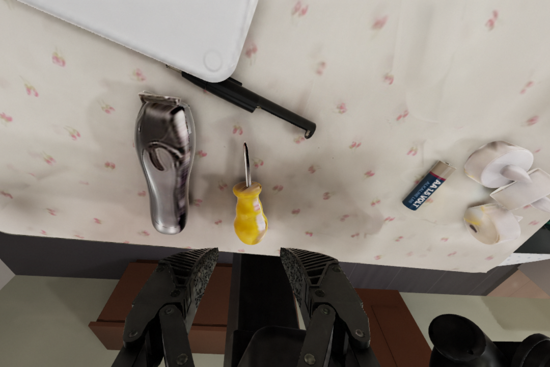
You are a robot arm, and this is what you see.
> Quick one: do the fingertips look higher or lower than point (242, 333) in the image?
Higher.
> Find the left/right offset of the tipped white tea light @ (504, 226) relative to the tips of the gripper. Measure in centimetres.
22.8 centimetres right.
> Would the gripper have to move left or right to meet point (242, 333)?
Left.
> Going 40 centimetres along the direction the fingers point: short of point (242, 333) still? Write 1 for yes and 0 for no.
0
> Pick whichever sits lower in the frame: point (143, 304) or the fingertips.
Point (143, 304).
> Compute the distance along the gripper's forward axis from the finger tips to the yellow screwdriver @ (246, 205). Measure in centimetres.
About 1.0 centimetres.
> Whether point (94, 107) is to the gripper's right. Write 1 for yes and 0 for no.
0
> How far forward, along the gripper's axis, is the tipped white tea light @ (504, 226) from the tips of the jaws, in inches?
About 0.3 inches.
